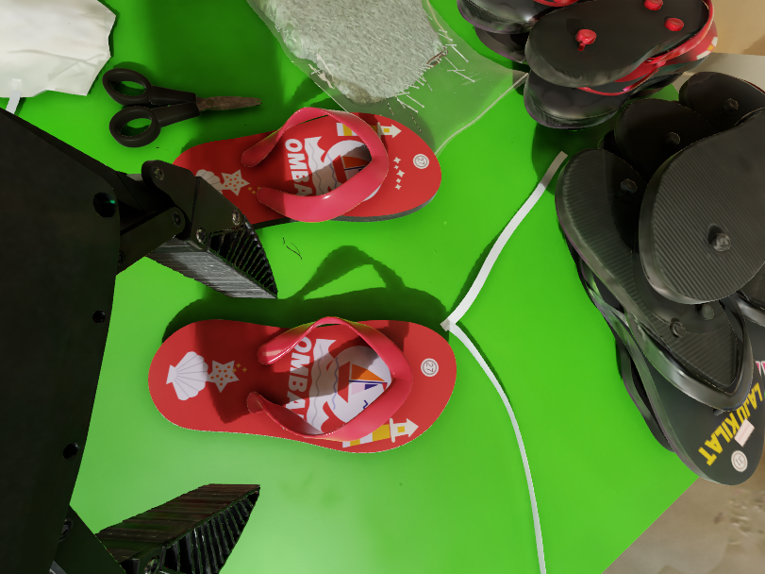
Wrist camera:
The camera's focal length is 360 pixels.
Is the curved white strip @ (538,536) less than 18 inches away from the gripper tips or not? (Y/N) Y
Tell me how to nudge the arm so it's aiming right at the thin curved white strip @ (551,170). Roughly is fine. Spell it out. right eight inches, up seven inches
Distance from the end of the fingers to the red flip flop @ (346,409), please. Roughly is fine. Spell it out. two inches
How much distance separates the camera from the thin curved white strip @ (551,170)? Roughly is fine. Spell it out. twelve inches
